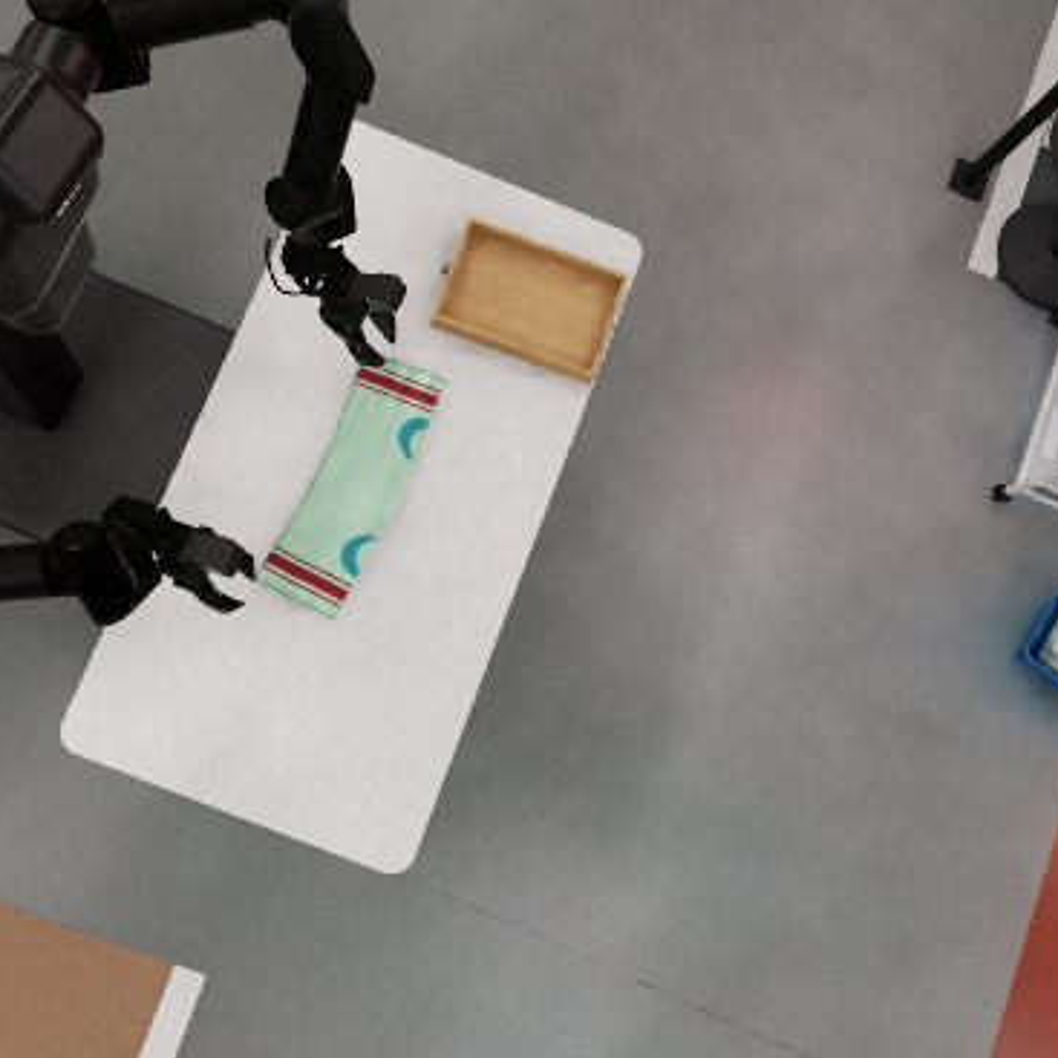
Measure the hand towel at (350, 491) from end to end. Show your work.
True span ≈ 45.3 cm
Opposite edges: (296, 602), (412, 366)
Apparent span = sqrt((412 - 296)^2 + (602 - 366)^2) = 263 px
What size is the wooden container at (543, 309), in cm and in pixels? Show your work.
True span ≈ 31.4 cm
Opposite edges: (442, 268), (610, 330)
Apparent span = sqrt((610 - 442)^2 + (330 - 268)^2) = 179 px
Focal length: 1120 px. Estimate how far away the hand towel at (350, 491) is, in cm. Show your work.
Distance = focal length * true span / apparent span = 1120 * 45.3 / 263 = 192.9 cm
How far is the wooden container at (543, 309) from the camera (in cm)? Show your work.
Distance = focal length * true span / apparent span = 1120 * 31.4 / 179 = 196.5 cm
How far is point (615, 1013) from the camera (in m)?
2.578
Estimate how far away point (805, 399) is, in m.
2.865
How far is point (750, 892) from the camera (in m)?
2.656
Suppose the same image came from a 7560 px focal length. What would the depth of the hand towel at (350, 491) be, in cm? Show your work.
Distance = focal length * true span / apparent span = 7560 * 45.3 / 263 = 1302.2 cm
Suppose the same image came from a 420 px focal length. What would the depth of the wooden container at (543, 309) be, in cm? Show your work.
Distance = focal length * true span / apparent span = 420 * 31.4 / 179 = 73.7 cm
